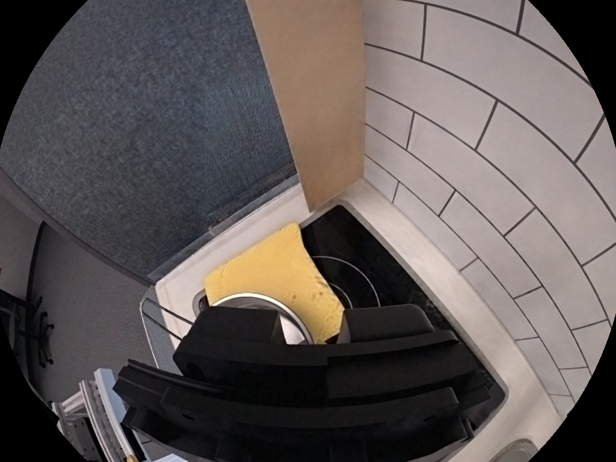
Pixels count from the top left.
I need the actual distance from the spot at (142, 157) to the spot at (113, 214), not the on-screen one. ~109 mm
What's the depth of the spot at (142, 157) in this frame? ~236 mm
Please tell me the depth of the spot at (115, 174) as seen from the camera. ~221 mm
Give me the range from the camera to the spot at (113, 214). ~252 mm
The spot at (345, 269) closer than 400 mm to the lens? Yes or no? Yes
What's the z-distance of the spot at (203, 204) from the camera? ~356 mm
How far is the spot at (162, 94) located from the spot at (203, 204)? ~203 mm
